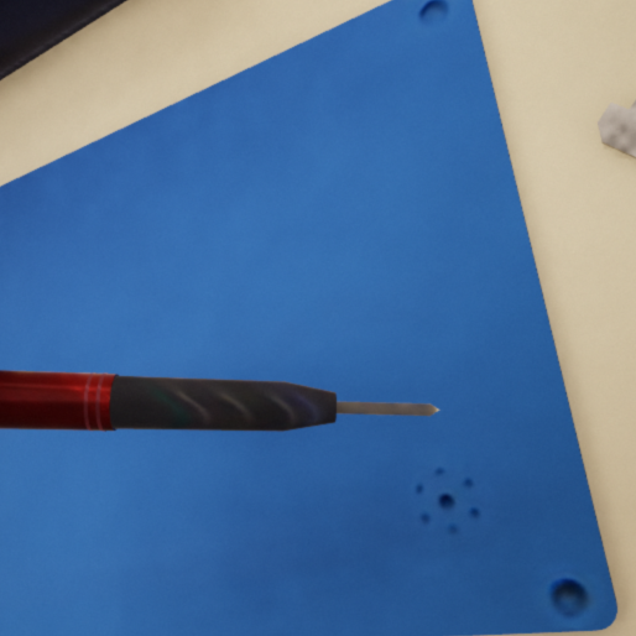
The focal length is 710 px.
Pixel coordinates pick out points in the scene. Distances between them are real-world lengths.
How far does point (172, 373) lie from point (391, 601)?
0.104 meters

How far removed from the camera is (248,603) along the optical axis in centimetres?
22.1

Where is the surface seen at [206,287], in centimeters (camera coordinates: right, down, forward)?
(-3.9, -1.1, 24.3)

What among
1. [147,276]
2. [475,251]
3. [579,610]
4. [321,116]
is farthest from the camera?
[147,276]

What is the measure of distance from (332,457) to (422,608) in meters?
0.049

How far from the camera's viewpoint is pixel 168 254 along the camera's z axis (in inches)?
9.87

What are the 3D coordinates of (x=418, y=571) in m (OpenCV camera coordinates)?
(0.028, 0.072, 0.201)

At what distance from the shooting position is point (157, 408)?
0.469ft

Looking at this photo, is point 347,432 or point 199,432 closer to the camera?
point 347,432

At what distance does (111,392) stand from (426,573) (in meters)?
0.109

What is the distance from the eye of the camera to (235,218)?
0.790 ft

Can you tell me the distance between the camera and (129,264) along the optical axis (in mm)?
258

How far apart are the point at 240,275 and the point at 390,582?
108 millimetres

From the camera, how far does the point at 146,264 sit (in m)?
0.254

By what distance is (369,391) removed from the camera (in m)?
0.214

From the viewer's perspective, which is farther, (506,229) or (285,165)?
(285,165)

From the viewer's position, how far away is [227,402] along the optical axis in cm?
14.4
